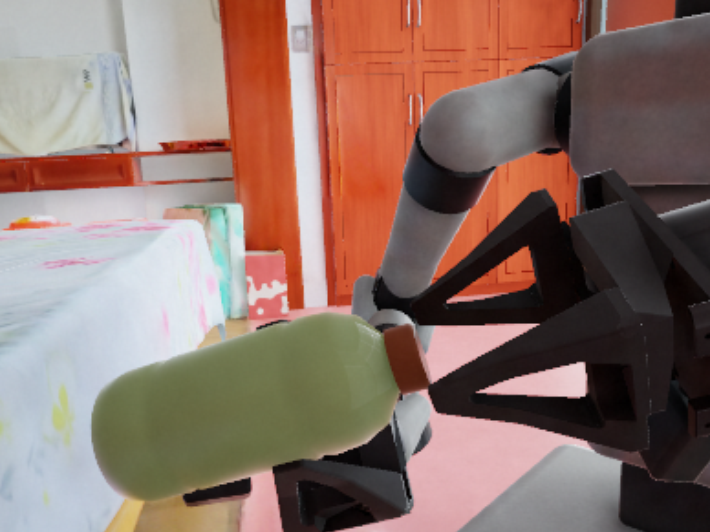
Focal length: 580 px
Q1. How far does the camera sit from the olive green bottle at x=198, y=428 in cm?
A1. 23.7 centimetres

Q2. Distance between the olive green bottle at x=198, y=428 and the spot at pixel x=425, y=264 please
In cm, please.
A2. 47.9 centimetres

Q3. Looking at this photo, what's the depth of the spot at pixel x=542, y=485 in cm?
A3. 80.1 centimetres

